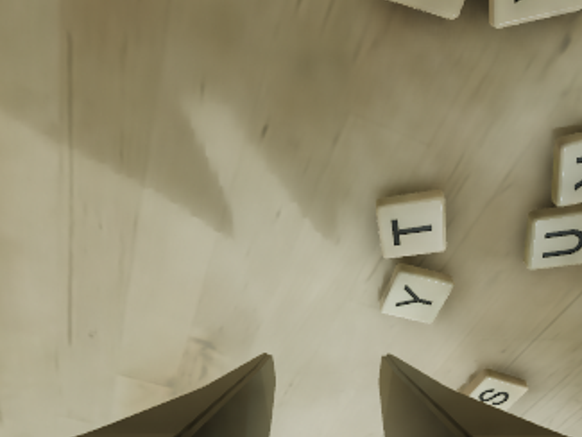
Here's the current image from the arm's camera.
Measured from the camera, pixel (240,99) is 4.6 inches away.
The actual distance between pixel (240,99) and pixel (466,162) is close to 2.4 inches.
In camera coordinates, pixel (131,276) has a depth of 5.9 inches.
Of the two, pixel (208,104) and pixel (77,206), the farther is pixel (77,206).
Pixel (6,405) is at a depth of 7.8 inches.
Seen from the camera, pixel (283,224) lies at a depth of 5.2 inches.
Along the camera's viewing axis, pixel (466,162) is 4.6 inches out.
